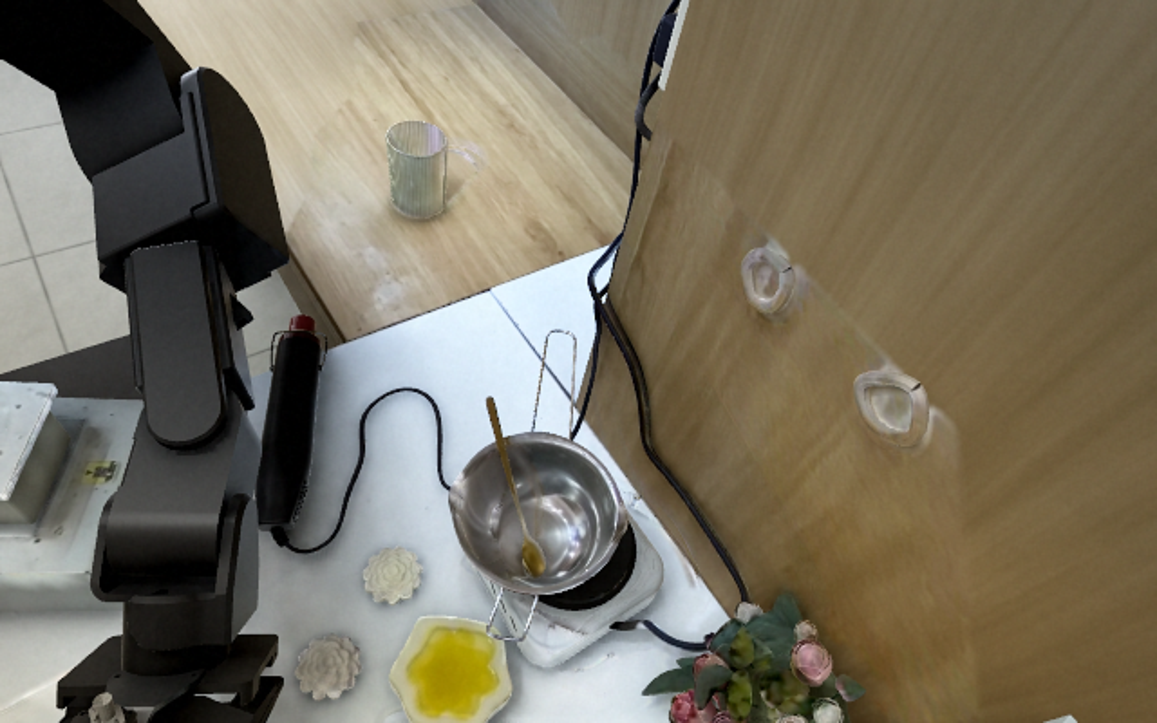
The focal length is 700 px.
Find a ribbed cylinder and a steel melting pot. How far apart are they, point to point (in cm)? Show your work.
Ribbed cylinder: at (414, 150), depth: about 85.9 cm
Steel melting pot: at (561, 479), depth: about 58.1 cm
Offset across the image: about 40.1 cm
Depth offset = 85.9 - 58.1 = 27.8 cm
Straight-line distance = sqrt(offset across the image^2 + depth offset^2) = sqrt(40.1^2 + 27.8^2) = 48.8 cm
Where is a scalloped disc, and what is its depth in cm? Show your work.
Position in the image: (326, 664)
Edge pixels: (309, 648), (349, 688)
Apparent size = sqrt((349 - 309)^2 + (688 - 648)^2) = 57 px
True size: about 4.4 cm
Distance = focal length * true size / apparent size = 700 * 4.4 / 57 = 54.0 cm
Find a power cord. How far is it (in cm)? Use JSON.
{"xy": [736, 575], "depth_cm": 57.8}
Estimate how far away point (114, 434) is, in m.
0.54
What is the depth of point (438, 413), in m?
0.69
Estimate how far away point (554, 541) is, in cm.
57.0
